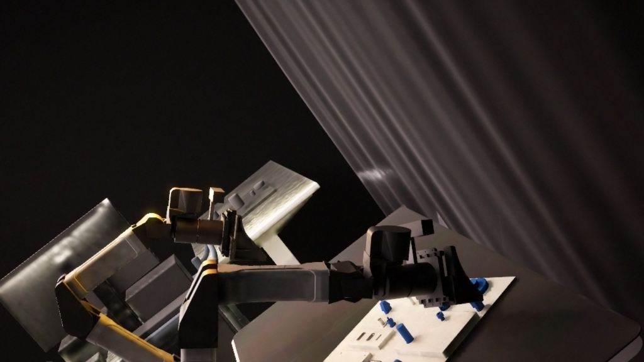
Tell me the distance from the viewpoint to the surface at (66,244).
Options: 9.8 feet | 5.5 feet

9.8 feet

Between the surface at (349,325) and the surface at (161,342), which is at greater depth?
Options: the surface at (161,342) | the surface at (349,325)

the surface at (161,342)

At what distance from the camera does the surface at (190,314) appear?
Options: 10.6 feet | 4.2 feet | 6.7 feet | 16.8 feet

4.2 feet

depth of the surface at (393,219)
Options: 2.2 feet | 13.5 feet | 4.1 feet | 7.4 feet

7.4 feet

